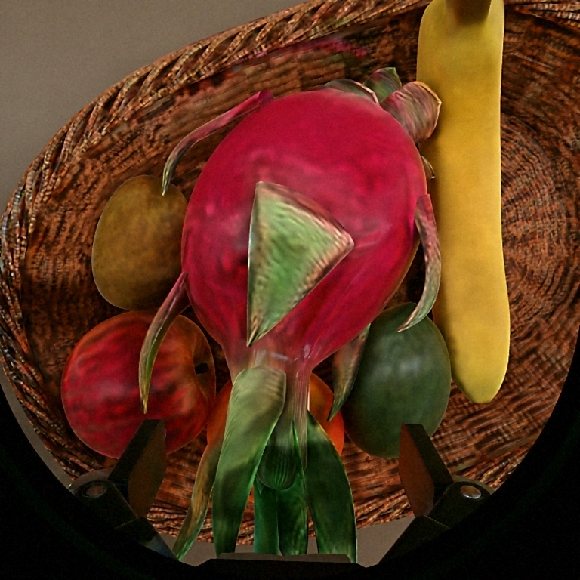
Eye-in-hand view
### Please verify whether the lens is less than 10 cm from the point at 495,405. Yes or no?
no

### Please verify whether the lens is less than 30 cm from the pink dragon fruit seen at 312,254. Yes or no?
yes

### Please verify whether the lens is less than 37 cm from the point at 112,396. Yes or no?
yes

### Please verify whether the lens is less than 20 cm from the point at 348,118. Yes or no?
yes

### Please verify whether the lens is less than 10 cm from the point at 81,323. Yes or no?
no

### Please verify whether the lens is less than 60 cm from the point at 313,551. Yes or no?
yes

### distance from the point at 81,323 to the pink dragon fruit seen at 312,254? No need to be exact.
around 16 cm

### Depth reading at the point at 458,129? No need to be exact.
around 19 cm

